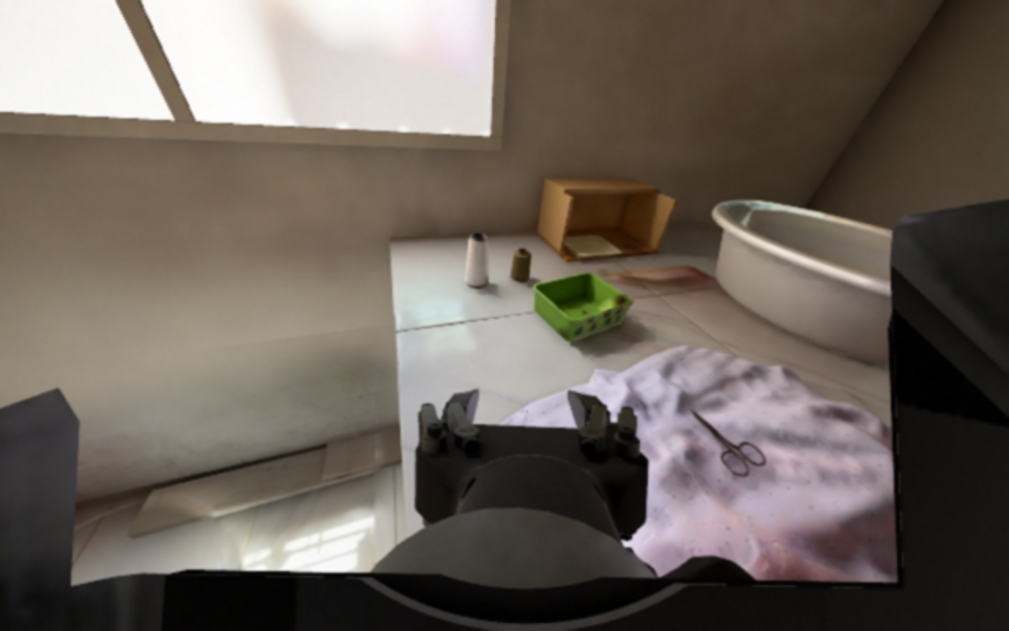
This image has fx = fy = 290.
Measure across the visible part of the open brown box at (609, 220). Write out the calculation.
True size ≈ 35.3 cm
Opposite edges: (539, 220), (670, 220)
Size in the image = 670 - 539 = 131 px
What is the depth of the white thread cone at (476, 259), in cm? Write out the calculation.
True size ≈ 11.2 cm
Opposite edges: (476, 233), (476, 288)
Size in the image = 288 - 233 = 55 px
Distance from the camera = focal length · true size / size in the image = 290 · 11.2 / 55 = 59.1 cm
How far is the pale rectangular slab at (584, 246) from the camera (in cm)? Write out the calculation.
True size ≈ 13.9 cm
Opposite edges: (567, 246), (614, 246)
Size in the image = 614 - 567 = 47 px
Distance from the camera = focal length · true size / size in the image = 290 · 13.9 / 47 = 85.8 cm
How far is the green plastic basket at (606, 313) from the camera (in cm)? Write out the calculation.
True size ≈ 16.4 cm
Opposite edges: (540, 316), (624, 295)
Size in the image = √((624 - 540)² + (316 - 295)²) = 87 px
Distance from the camera = focal length · true size / size in the image = 290 · 16.4 / 87 = 54.7 cm
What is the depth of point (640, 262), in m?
0.798
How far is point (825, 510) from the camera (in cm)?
28.1
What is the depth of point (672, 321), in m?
0.586
